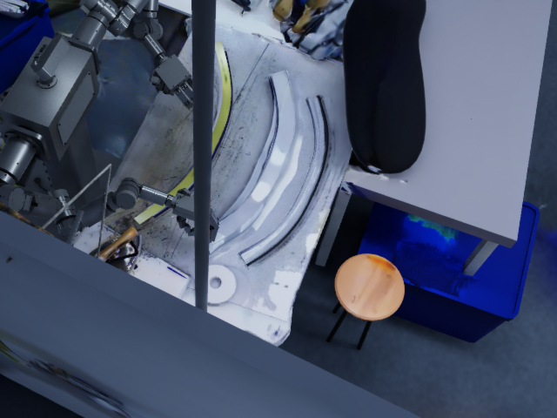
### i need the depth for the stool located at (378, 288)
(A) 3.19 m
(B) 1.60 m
A

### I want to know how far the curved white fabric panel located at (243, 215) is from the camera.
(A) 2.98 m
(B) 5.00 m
A

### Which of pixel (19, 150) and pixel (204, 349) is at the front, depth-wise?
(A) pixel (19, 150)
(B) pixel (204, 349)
B

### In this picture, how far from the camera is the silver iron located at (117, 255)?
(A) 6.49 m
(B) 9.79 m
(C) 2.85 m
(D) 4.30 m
C

